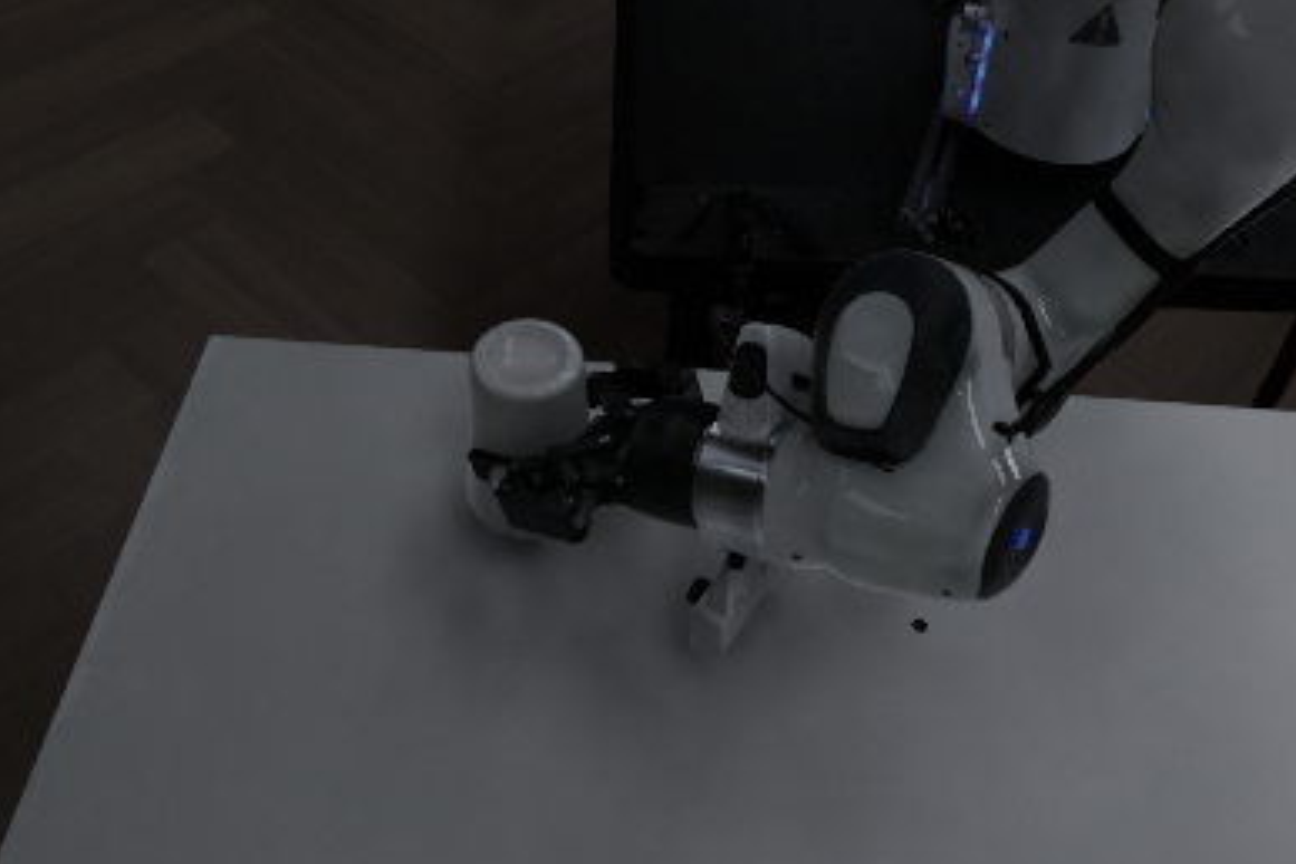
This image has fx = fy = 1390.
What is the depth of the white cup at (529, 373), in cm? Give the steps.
True span ~ 8.3 cm
Endpoints: (529, 318), (529, 454)
Span in the image = 454 - 318 = 136 px
Depth = focal length * true span / span in the image = 1390 * 8.3 / 136 = 84.8 cm
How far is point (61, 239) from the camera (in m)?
2.16
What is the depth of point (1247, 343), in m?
2.20
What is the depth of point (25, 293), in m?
2.08
